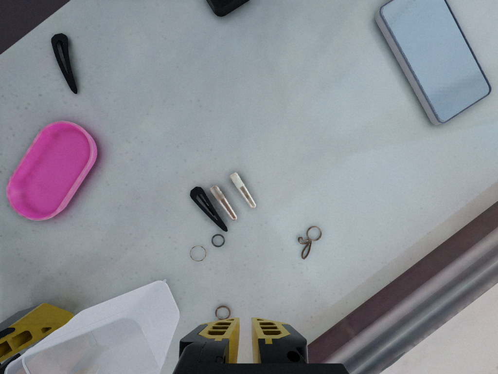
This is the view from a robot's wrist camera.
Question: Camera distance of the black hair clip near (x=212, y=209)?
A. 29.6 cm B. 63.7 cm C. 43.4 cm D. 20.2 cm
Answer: D

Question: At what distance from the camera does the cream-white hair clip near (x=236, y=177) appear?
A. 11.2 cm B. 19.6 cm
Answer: B

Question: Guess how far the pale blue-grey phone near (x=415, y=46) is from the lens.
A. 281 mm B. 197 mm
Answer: B

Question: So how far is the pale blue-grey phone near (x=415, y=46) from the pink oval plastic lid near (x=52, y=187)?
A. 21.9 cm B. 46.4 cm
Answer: B

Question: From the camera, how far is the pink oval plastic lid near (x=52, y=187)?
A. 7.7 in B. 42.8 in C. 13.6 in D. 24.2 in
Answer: A

